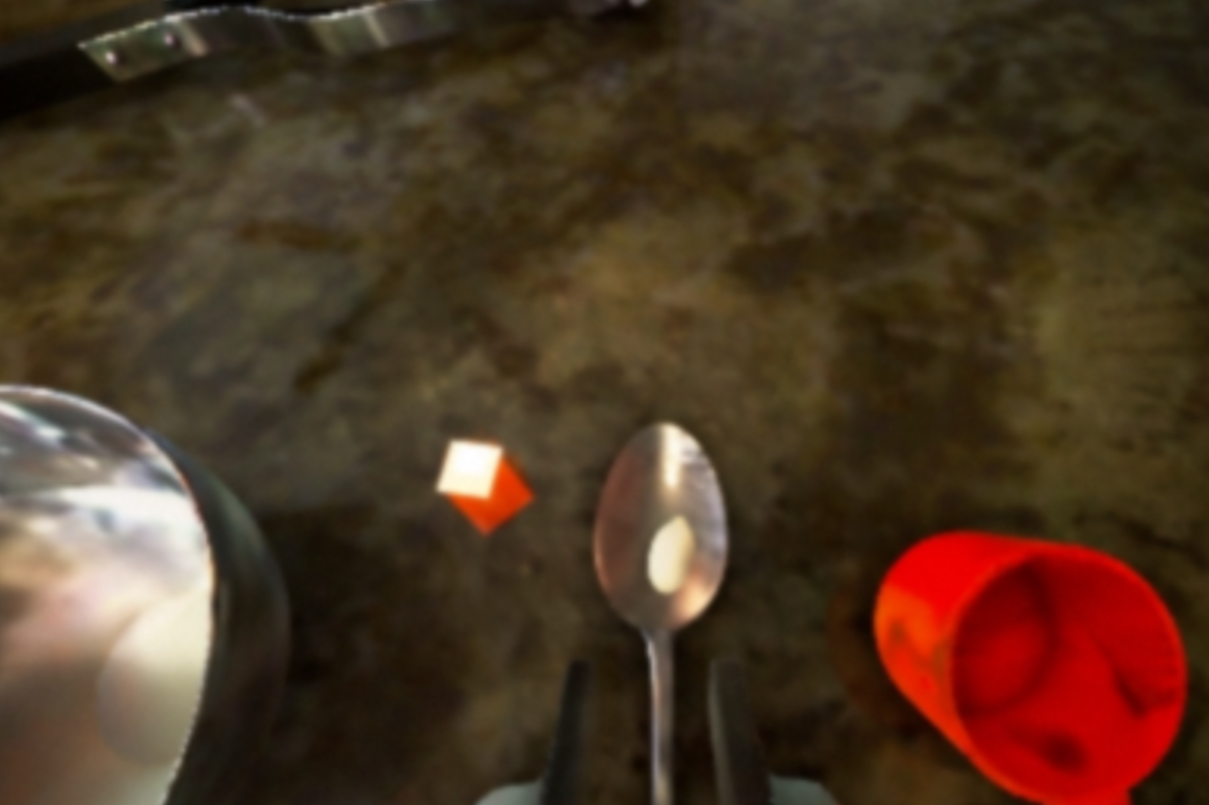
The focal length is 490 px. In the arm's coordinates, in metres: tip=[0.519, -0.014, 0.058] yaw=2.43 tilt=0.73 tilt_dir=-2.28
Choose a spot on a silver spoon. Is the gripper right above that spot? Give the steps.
Silver spoon: pixel (681, 471)
Where the gripper would land: (655, 683)
Offset right in the image ≈ 0.007 m
Offset up in the image ≈ 0.058 m
Image right, in the arm's axes = (cos(yaw), sin(yaw)) = (cos(2.43), sin(2.43)) = (-0.757, 0.653)
Image up, in the arm's axes = (-sin(yaw), cos(yaw)) = (-0.653, -0.757)
Move = offset right × image right + offset up × image up = 0.007 × (-0.757, 0.653) + 0.058 × (-0.653, -0.757) = (-0.043, -0.039) m
Goal = tip + move = (0.519, -0.014) + (-0.043, -0.039) = (0.476, -0.053) m
Distance to move = √((-0.043)² + (-0.039)²) = 0.058 m
Lined up (within 0.02 m)? 0.058 ≥ 0.02, so no
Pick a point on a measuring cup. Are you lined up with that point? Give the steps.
Measuring cup: pixel (1060, 681)
Where the gripper would land: (655, 683)
Offset right in the image ≈ 0.104 m
Offset up in the image ≈ 0.001 m
Image right, in the arm's axes = (cos(yaw), sin(yaw)) = (cos(2.43), sin(2.43)) = (-0.757, 0.653)
Image up, in the arm's axes = (-sin(yaw), cos(yaw)) = (-0.653, -0.757)
Move = offset right × image right + offset up × image up = 0.104 × (-0.757, 0.653) + 0.001 × (-0.653, -0.757) = (-0.079, 0.067) m
Goal = tip + move = (0.519, -0.014) + (-0.079, 0.067) = (0.440, 0.053) m
Distance to move = √((-0.079)² + 0.067²) = 0.104 m
Lined up (within 0.02 m)? 0.104 ≥ 0.02, so no
